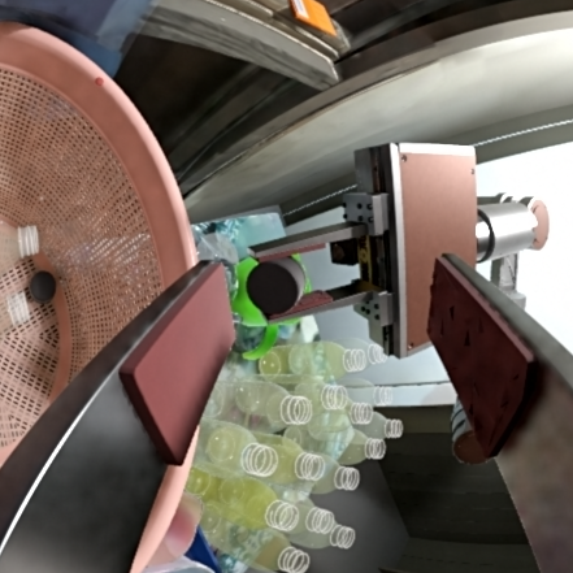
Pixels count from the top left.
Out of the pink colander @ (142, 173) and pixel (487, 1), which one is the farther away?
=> pixel (487, 1)
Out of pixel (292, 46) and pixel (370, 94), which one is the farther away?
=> pixel (370, 94)
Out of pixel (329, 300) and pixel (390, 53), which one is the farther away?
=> pixel (390, 53)
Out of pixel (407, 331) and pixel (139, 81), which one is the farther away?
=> pixel (139, 81)
